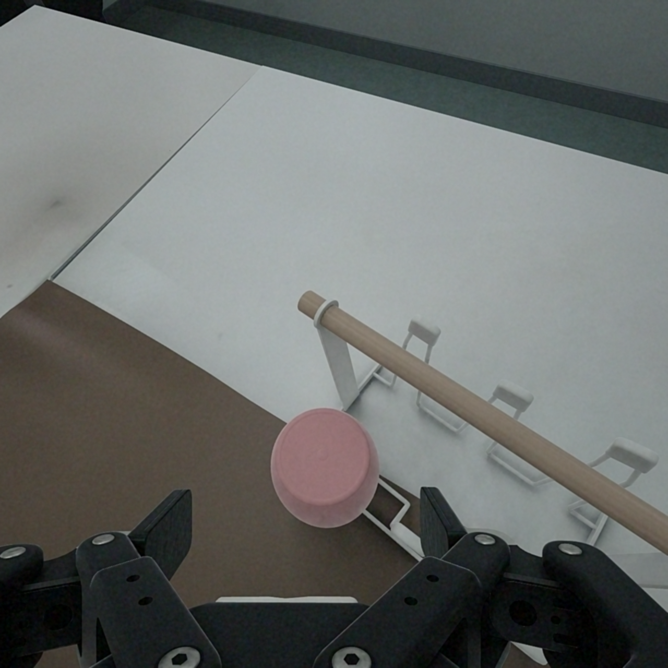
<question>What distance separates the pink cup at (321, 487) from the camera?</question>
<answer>The pink cup at (321, 487) sits about 227 millimeters away.</answer>
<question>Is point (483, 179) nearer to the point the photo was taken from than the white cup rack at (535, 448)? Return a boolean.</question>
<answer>False</answer>
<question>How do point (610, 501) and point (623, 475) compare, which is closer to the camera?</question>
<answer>The nearer one is point (610, 501).</answer>
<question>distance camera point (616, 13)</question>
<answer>I'd say 1389 millimeters.</answer>
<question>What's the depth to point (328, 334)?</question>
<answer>The camera is 272 millimeters from point (328, 334).</answer>
